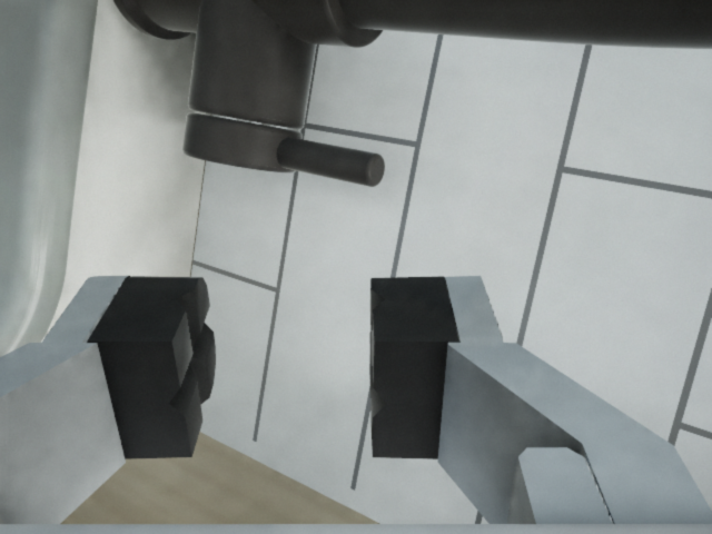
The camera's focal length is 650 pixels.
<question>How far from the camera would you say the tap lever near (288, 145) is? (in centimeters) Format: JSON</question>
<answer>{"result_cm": 15.2}</answer>
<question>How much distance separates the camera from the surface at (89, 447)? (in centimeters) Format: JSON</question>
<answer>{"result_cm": 7.4}</answer>
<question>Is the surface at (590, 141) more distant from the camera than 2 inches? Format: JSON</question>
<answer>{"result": true}</answer>
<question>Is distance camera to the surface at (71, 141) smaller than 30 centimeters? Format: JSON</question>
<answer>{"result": true}</answer>
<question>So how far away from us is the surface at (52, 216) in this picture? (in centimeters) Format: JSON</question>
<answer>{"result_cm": 15.9}</answer>
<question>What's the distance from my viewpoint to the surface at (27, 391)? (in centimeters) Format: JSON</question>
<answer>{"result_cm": 6.4}</answer>
